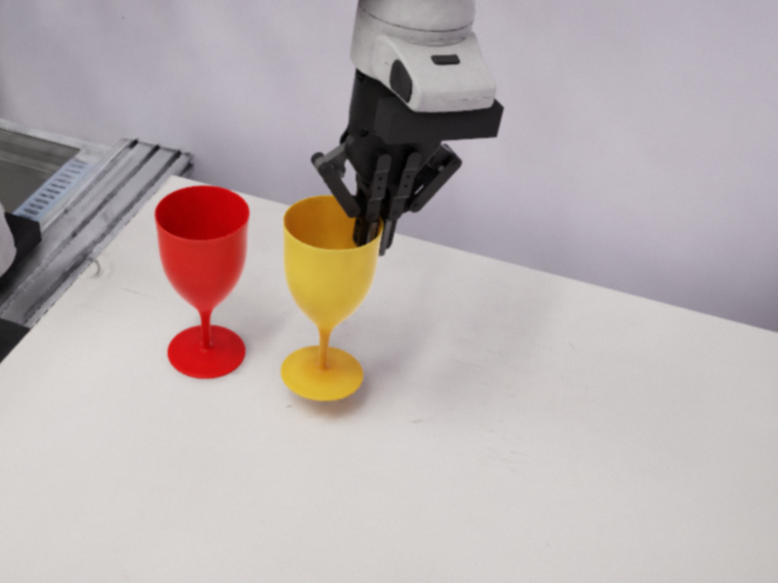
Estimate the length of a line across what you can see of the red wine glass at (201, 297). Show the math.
Actual span ~ 18.4 cm
Opposite edges: (201, 185), (201, 378)
Apparent span = 378 - 185 = 193 px
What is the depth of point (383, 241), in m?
0.97
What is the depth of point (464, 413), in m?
1.05
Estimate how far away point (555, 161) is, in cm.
120.2
